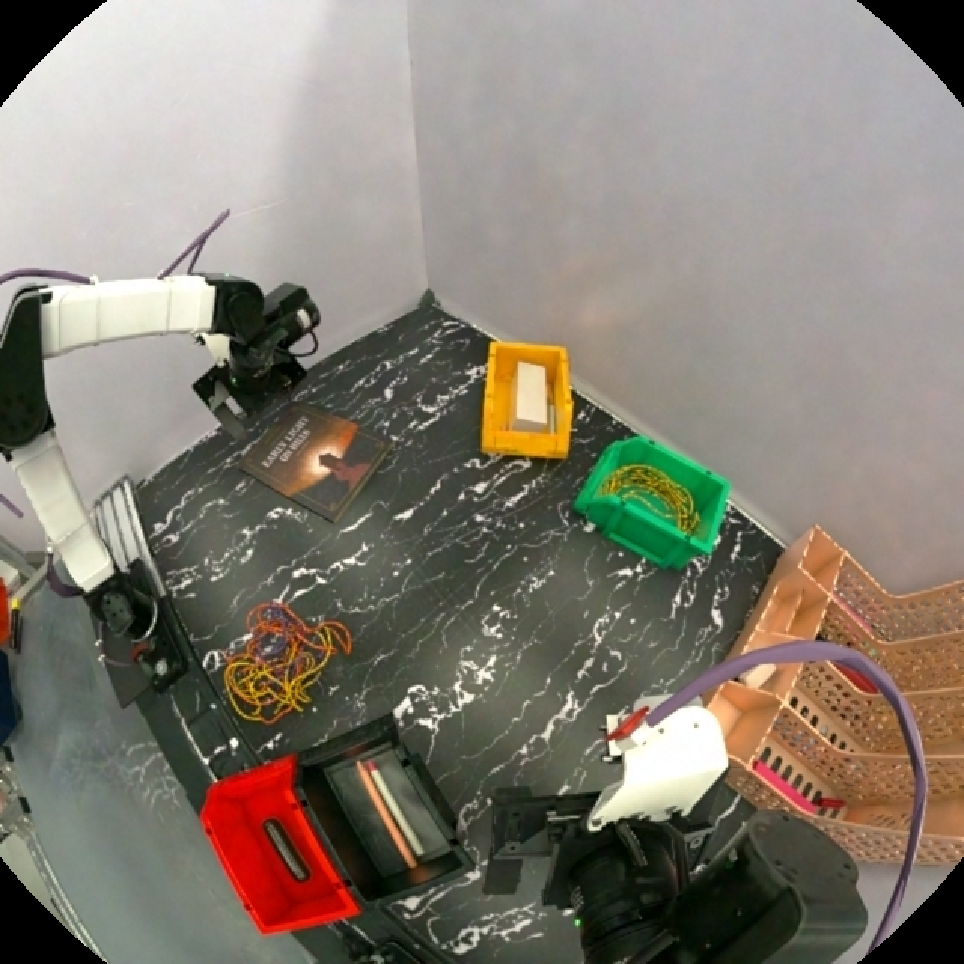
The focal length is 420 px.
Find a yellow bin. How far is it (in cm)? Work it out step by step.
Pixel: (506, 439)
Endpoints: (485, 397), (573, 403)
Size in pixels = sqrt((573 - 485)^2 + (403 - 397)^2) = 88 px
Actual size ≈ 12.4 cm
Distance from the camera = focal length * actual size / size in pixels = 420 * 12.4 / 88 = 59.2 cm
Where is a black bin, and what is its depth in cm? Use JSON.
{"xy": [374, 865], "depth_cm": 30.6}
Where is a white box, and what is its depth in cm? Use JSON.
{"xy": [533, 378], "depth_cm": 62.5}
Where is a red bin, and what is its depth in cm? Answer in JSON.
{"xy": [252, 799], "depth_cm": 33.5}
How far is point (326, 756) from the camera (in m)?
0.337
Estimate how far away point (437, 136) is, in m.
0.540
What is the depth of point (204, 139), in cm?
35.8
